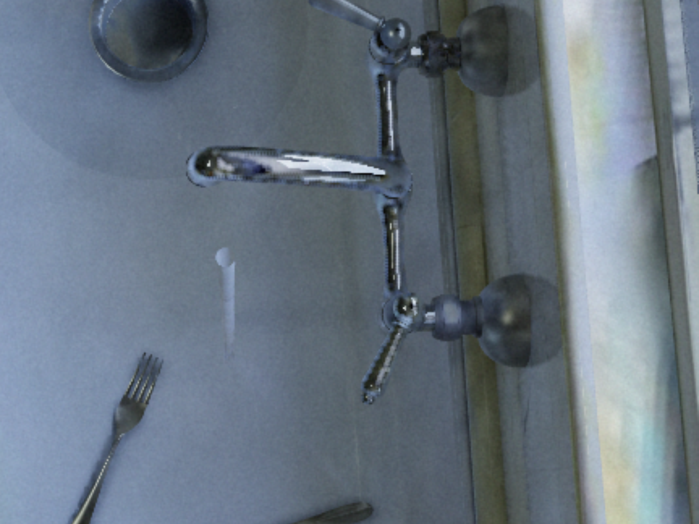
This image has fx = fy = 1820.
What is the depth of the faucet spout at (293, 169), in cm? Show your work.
Actual span ≈ 16.7 cm
Edges: (189, 164), (410, 176)
Span in pixels = √((410 − 189)² + (176 − 164)²) = 221 px
Distance = focal length × actual span / span in pixels = 1820 × 16.7 / 221 = 137.5 cm
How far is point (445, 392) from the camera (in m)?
1.522
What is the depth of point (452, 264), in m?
1.515
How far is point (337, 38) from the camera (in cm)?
169.5
